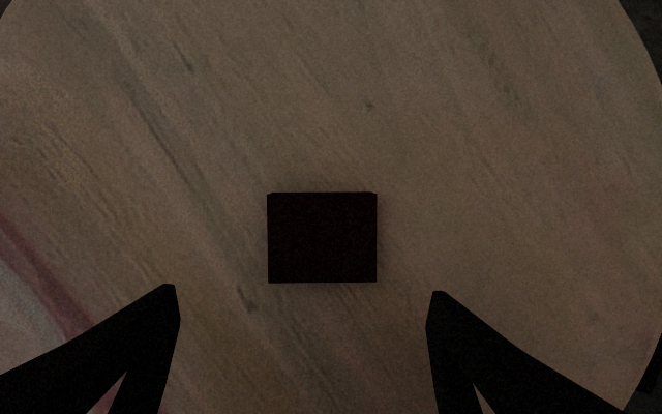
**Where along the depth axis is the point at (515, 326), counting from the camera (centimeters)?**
18.3 cm

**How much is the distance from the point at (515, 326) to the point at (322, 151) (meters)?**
0.114 m

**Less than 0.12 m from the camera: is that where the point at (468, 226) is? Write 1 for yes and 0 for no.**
0

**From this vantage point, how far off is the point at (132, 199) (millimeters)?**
175 mm

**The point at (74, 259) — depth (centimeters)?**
17.6 cm

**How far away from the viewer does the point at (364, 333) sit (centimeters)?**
18.1 cm

